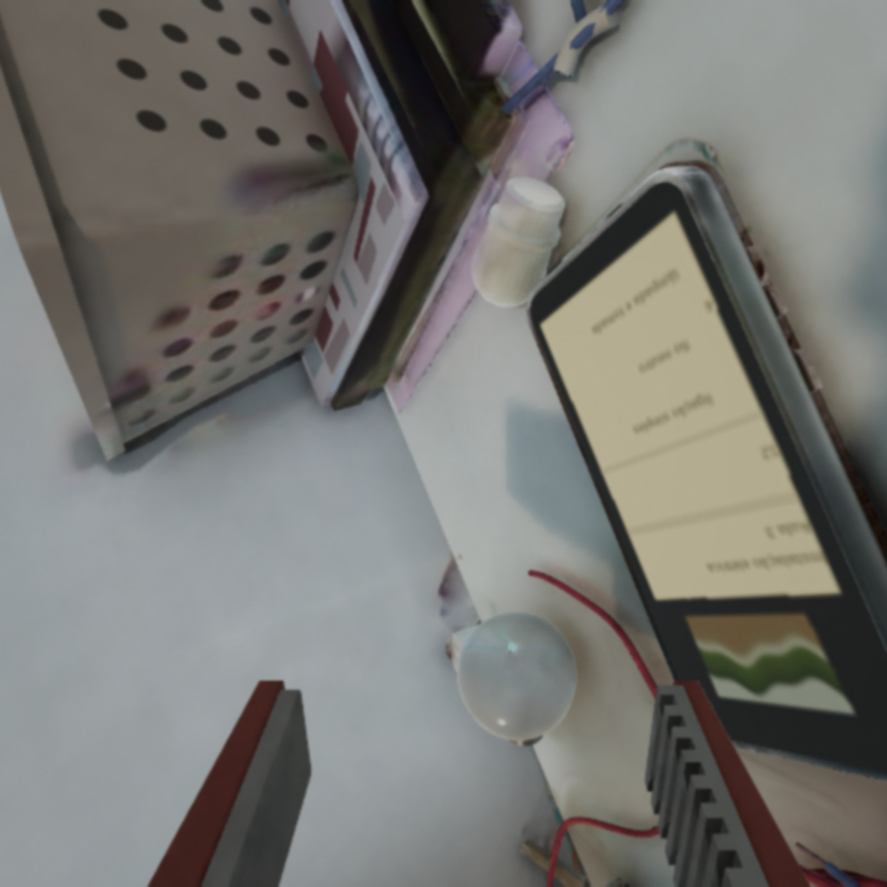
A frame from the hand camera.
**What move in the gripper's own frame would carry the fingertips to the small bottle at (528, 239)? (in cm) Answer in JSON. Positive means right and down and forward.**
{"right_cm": 2, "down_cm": -7, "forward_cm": 15}

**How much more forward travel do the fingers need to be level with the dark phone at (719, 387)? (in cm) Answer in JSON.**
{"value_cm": 8}

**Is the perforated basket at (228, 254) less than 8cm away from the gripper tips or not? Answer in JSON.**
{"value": false}

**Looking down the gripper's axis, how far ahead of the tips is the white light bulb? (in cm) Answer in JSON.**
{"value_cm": 14}

